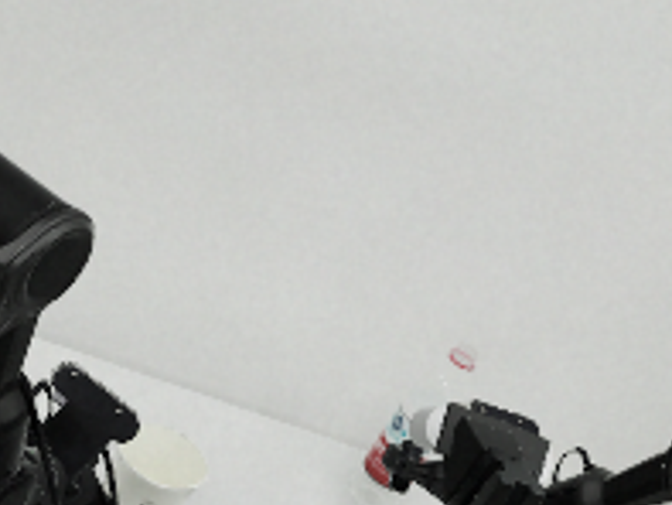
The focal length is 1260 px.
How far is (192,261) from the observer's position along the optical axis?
4.622ft

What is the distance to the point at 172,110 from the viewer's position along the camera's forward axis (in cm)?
132.0

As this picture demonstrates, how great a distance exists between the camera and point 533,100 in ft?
4.412

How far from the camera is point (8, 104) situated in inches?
51.35

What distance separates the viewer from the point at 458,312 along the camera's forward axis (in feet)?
4.828

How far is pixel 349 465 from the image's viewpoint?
1491 millimetres

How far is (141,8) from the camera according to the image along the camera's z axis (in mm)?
1266

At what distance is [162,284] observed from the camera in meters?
1.421

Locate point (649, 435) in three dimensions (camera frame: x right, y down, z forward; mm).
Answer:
(407, 236, 1593)

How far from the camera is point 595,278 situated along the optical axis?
1.464m
